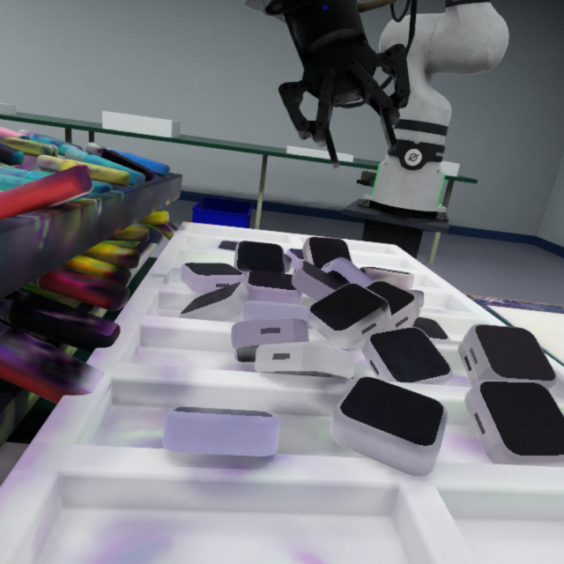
### depth from camera for point (505,538)
Give it in cm. No need to be exact.
18

### What's the front-to-back distance from point (488,396) to the rounded block seen at (217,300), relative to the camera, in cm? No need to be exact.
8

### Which one is more in the foreground, point (295,2) or point (94,278)?
point (94,278)

### What's the camera depth reading for point (148,450), in cm? No need to be exact.
18

### Between point (98,357) and point (32,552), which is at greater depth?
point (98,357)

